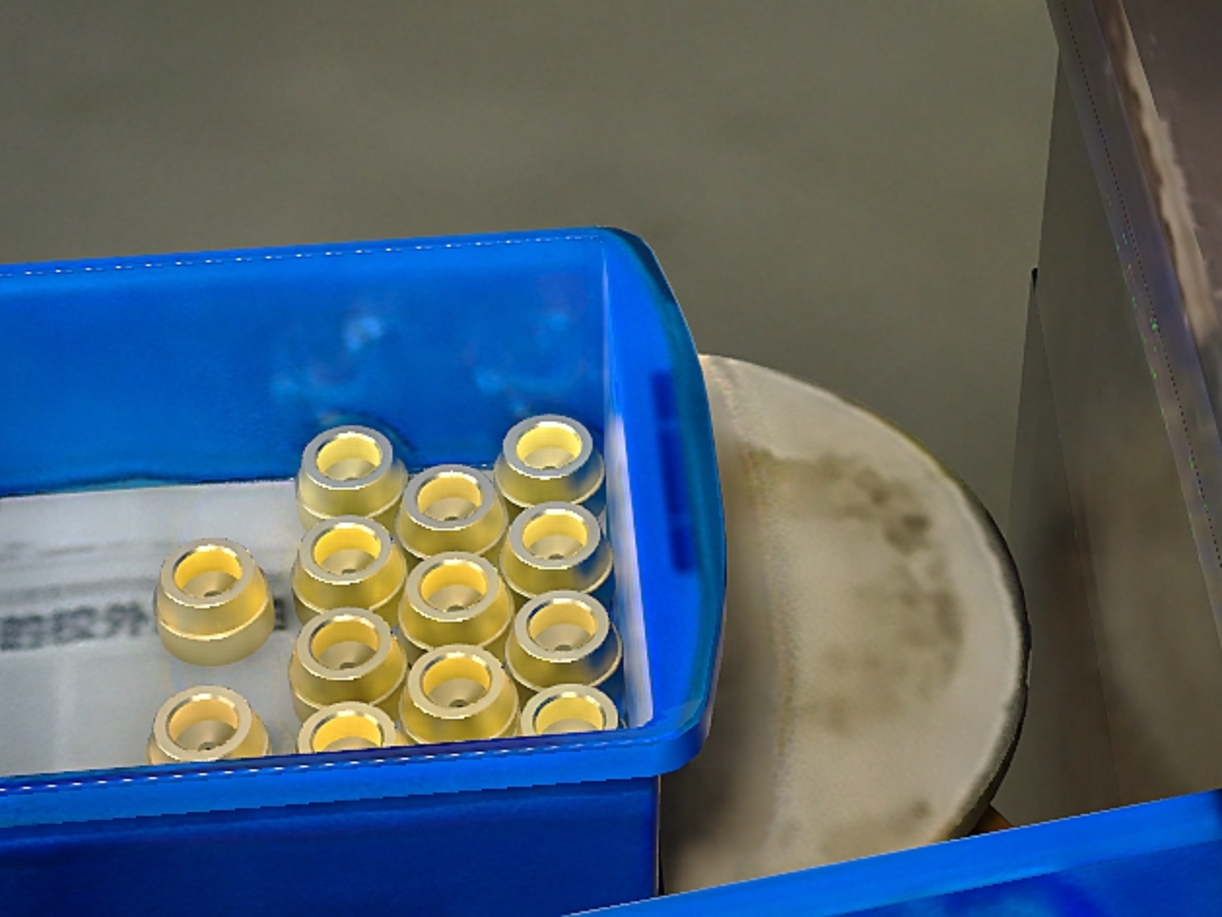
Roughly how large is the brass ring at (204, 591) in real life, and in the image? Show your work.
Actual span: about 4.4 cm
Opposite edges: (214, 538), (214, 666)
Apparent span = 666 - 538 = 128 px
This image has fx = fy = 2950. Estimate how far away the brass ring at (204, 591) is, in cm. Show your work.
Depth = focal length * actual span / apparent span = 2950 * 4.4 / 128 = 101.4 cm
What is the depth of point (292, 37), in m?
1.968
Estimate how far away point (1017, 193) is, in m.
1.855
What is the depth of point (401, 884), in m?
0.904
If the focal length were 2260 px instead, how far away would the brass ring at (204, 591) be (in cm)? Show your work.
Depth = focal length * actual span / apparent span = 2260 * 4.4 / 128 = 77.7 cm
